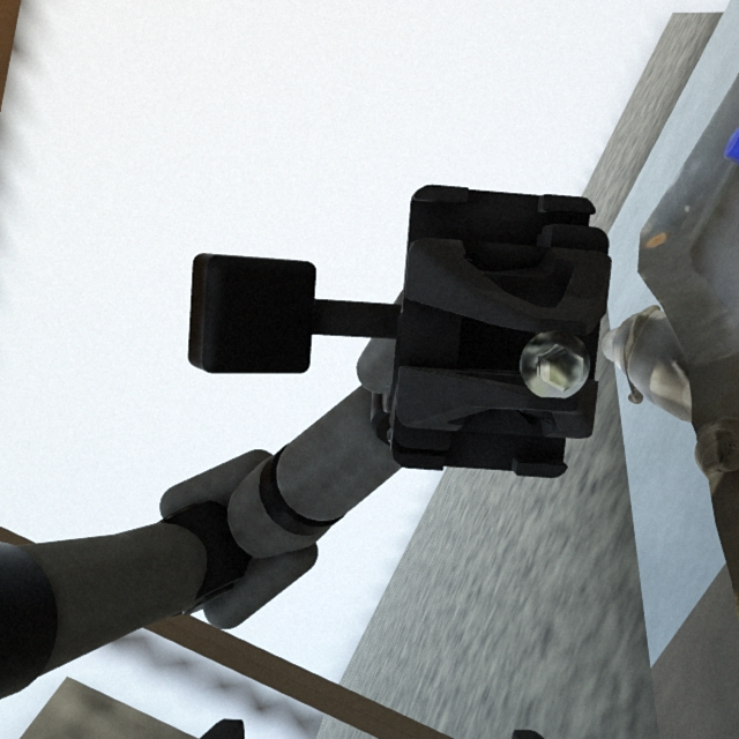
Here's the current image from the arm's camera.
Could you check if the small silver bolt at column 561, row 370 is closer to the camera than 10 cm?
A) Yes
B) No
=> B
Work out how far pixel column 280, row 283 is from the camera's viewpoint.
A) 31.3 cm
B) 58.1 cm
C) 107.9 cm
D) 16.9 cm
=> A
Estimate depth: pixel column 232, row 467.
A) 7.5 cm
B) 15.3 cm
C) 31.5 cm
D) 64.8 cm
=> D
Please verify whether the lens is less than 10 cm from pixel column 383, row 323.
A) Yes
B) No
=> B
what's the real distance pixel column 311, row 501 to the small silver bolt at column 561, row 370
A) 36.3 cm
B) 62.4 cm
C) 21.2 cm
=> A
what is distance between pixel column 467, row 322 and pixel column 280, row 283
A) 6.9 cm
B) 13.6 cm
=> A
